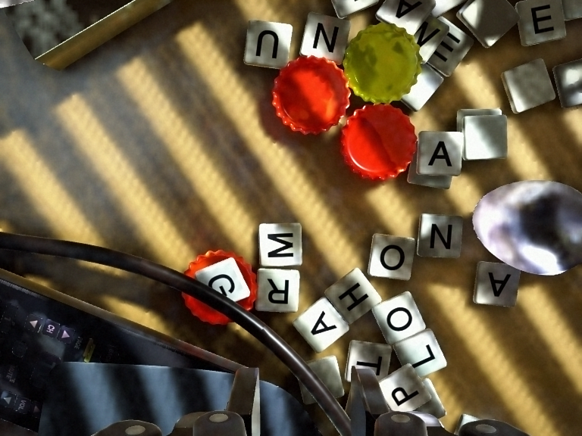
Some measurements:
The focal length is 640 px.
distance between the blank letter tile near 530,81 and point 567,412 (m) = 0.15
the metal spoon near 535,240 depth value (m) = 0.28
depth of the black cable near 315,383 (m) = 0.28
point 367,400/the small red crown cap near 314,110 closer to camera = point 367,400
